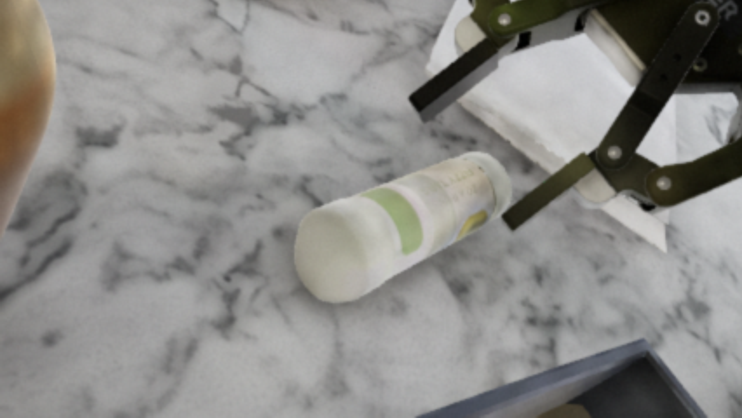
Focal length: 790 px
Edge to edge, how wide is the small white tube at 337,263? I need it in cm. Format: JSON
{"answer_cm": 2.8}

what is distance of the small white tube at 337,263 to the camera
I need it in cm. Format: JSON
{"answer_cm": 23.6}

